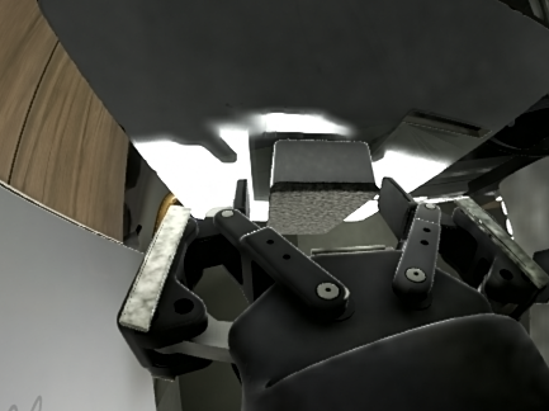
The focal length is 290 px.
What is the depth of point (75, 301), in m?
0.484
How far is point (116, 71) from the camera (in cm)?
8.9
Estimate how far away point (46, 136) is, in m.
0.414
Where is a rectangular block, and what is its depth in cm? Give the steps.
Location: (310, 178)
Endpoints: (270, 187), (379, 187)
Size in pixels = 379 − 270 = 109 px
Physical size ≈ 5.2 cm
Depth = focal length × physical size ÷ size in pixels = 290 × 5.2 ÷ 109 = 13.8 cm
